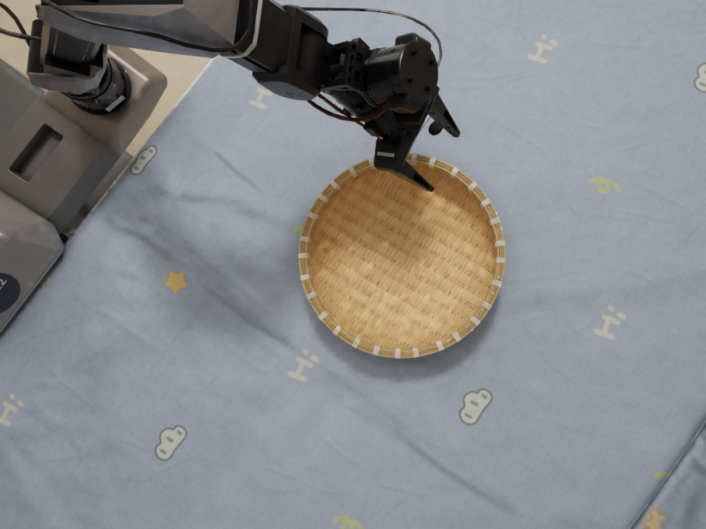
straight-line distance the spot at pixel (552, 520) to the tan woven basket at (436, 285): 35.9 cm.
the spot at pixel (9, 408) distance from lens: 82.6 cm.
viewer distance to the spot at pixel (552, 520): 69.9 cm.
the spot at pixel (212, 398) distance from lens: 78.5 cm.
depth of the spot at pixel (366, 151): 80.8 cm.
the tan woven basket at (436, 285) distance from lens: 76.0 cm.
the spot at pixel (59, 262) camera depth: 85.5 cm.
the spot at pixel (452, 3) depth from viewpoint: 82.5 cm.
